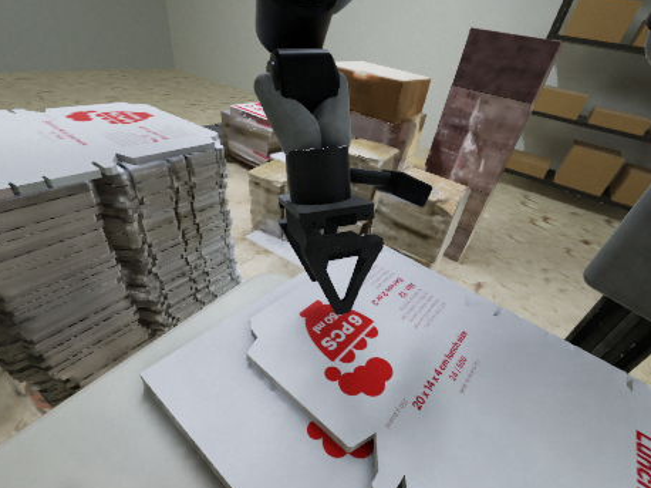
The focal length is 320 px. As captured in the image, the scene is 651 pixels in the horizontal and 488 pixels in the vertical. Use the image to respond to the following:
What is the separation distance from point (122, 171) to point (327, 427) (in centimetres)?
40.8

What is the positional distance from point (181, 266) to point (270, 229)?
45.61 inches

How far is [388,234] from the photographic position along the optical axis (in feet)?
4.283

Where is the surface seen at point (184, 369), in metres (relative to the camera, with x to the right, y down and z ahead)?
(-0.132, 0.118, 0.296)

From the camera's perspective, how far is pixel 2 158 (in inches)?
15.63

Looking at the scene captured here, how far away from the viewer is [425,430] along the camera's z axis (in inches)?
10.41

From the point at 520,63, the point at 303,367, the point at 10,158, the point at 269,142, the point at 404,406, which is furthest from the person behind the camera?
the point at 269,142

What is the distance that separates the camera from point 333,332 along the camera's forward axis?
1.119 feet

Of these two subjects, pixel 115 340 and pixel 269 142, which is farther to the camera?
pixel 269 142

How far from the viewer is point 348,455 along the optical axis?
9.84 inches

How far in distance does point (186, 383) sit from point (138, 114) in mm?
525

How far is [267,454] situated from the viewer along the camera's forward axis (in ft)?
0.802

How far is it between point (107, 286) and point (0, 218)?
155 mm

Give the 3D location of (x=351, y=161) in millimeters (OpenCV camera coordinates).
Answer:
(105, -327, 1306)

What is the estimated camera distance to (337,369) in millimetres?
304

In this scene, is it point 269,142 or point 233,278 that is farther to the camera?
point 269,142

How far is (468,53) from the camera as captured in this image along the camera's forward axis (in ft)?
4.473
